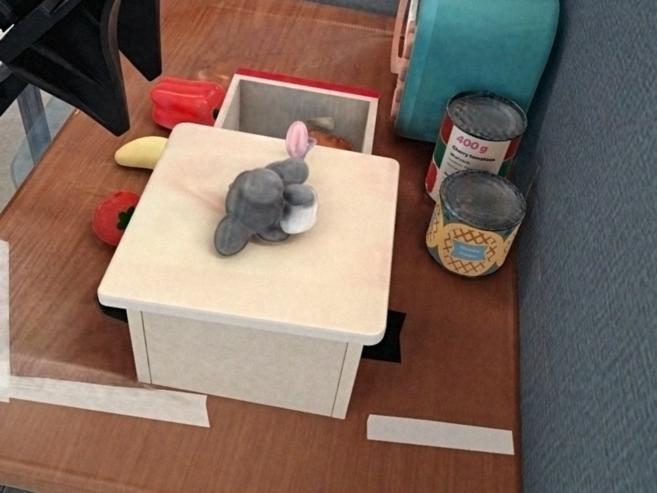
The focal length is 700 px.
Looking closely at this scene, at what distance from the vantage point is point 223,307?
1.199 feet

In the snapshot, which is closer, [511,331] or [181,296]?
[181,296]

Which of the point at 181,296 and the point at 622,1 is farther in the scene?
the point at 622,1

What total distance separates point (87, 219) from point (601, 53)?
385 millimetres

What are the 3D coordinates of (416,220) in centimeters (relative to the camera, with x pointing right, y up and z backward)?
(7.2, 2.1, -57.5)

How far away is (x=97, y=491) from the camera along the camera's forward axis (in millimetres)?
400

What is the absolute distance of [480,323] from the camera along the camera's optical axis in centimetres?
50.9

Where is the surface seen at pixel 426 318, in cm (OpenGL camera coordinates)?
(7.1, -5.2, -50.7)

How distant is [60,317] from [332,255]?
7.98 inches

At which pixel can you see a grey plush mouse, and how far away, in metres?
(262, 211), 0.378 metres

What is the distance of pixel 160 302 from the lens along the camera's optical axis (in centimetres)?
36.4

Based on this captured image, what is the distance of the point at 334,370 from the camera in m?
0.41

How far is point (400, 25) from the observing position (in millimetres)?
631

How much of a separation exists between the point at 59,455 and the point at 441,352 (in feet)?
0.83

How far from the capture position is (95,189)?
0.56m

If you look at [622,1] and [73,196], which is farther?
[73,196]

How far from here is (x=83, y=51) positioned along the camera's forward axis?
393mm

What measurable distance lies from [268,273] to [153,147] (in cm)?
22.9
